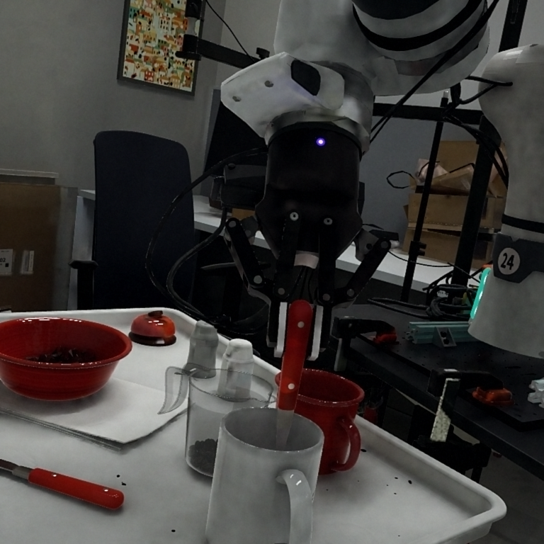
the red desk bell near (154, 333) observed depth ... 0.94 meters.
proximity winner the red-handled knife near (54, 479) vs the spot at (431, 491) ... The red-handled knife near (54, 479).
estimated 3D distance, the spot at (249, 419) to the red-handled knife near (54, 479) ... 0.17 meters.
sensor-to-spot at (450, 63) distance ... 0.50 meters.
